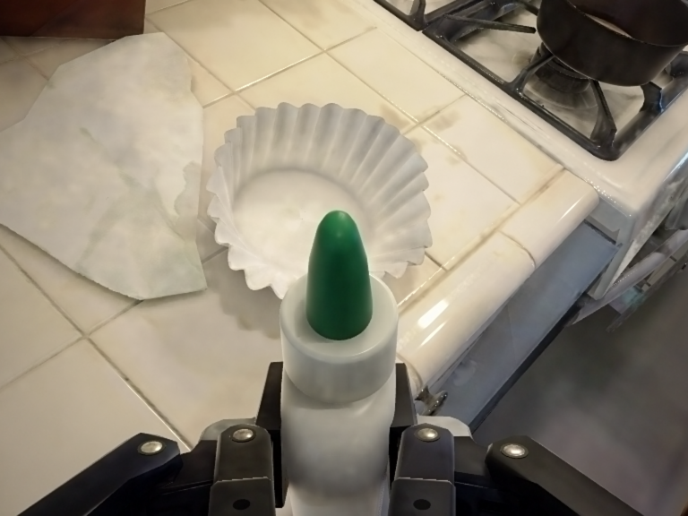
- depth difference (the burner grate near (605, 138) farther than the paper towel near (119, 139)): 6.5 inches
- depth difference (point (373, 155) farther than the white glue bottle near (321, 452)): 14.1 inches
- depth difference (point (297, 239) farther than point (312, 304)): 13.6 inches
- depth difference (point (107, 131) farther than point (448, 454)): 13.4 inches
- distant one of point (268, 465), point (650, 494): Point (650, 494)
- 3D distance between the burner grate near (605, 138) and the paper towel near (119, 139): 16.9 inches
